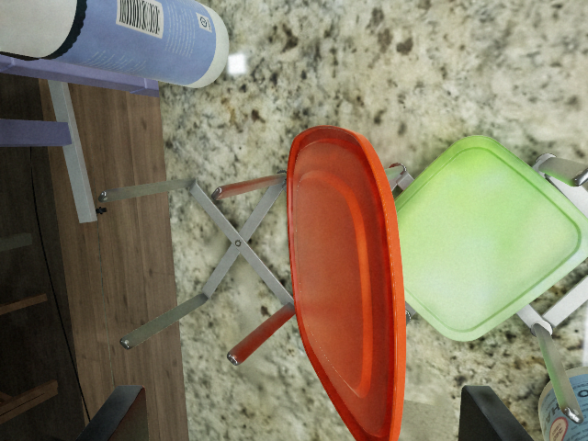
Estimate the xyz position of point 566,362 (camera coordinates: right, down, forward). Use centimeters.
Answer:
(17.3, 9.0, 25.8)

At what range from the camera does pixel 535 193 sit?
0.776 feet

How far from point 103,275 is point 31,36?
1.67 m

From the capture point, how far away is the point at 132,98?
1.46 m

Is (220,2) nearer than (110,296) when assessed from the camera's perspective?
Yes

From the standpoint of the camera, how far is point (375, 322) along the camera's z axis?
176 mm

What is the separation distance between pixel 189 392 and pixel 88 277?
153.3cm

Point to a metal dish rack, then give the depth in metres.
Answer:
(231, 189), 0.230 metres

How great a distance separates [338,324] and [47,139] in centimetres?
151.4

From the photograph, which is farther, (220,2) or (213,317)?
(213,317)

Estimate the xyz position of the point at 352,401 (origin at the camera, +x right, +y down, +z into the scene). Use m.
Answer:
(0.031, 0.096, 0.217)

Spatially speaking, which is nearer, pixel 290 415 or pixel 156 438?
pixel 290 415

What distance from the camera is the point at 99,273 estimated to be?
1689 mm

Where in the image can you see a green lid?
(496, 212)

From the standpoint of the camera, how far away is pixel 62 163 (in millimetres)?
1663

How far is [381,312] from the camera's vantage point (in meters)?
0.17

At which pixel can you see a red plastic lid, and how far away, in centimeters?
(321,180), 21.8 centimeters

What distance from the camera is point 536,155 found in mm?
245

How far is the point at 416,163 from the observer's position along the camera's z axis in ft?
0.90

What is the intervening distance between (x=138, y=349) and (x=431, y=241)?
1.67 meters
